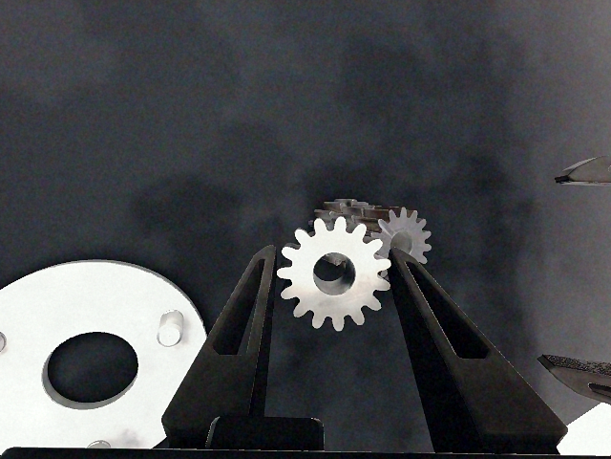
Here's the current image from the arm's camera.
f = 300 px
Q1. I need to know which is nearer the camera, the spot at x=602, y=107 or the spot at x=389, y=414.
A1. the spot at x=389, y=414

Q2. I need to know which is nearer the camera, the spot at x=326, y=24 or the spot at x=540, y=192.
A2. the spot at x=326, y=24

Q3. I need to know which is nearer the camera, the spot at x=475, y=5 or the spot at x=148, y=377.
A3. the spot at x=148, y=377

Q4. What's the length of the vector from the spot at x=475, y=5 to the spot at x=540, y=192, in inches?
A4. 7.8 inches

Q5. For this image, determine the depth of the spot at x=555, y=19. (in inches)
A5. 12.1 inches

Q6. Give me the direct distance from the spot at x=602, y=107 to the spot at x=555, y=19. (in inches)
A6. 4.8 inches

